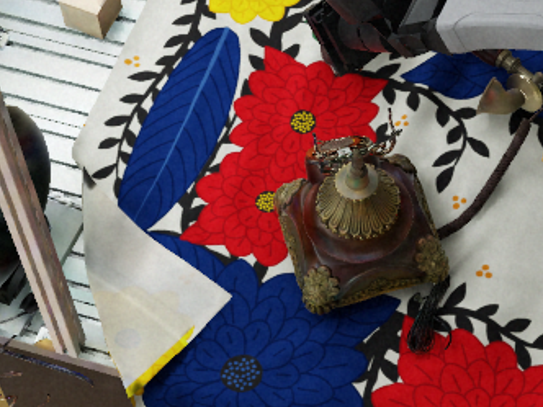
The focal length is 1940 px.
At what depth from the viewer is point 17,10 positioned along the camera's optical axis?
8.720ft

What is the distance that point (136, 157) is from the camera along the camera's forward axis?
8.271 ft

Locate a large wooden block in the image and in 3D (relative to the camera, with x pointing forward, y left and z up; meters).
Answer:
(79,8), at (2.581, 0.255, 0.259)

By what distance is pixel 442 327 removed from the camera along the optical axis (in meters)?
2.363

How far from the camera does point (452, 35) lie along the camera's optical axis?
229.4 cm

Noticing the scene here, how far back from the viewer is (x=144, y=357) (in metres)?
2.353

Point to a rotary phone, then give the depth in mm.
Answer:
(334, 221), 2326 mm

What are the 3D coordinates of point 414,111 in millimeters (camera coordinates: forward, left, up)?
(2511, -186, 119)

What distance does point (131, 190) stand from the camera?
2.487 meters

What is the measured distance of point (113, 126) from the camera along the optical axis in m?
2.549

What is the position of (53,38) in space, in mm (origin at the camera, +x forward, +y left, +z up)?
(2630, 295, 224)

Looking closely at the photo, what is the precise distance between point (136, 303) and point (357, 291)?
27.4 cm

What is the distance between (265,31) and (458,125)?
0.979 ft

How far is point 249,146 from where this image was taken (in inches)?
99.01
